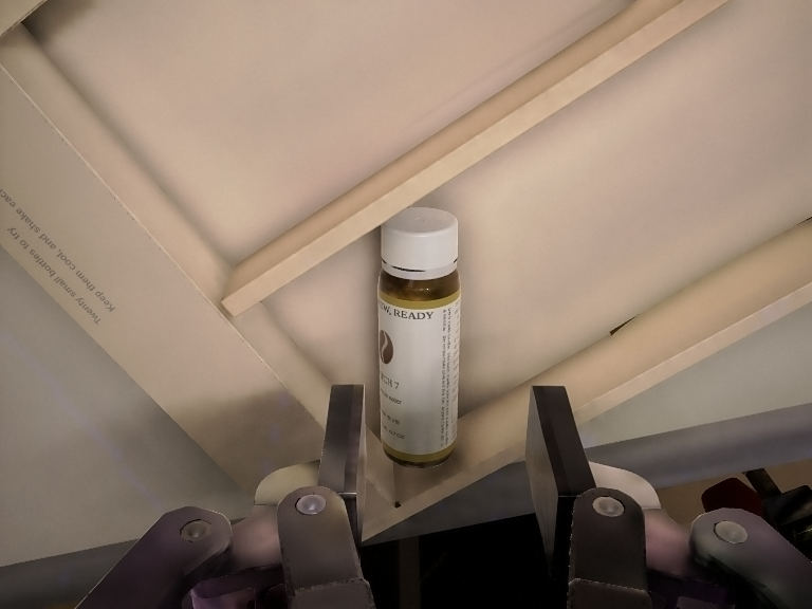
I'm curious how wide the white bottle at (420, 393) is. Measure in millimeters. Leave out the unit. Answer: 23
Distance of the white bottle at (420, 393) from the lens? Measure in millimeters. Leave out the unit. Answer: 242
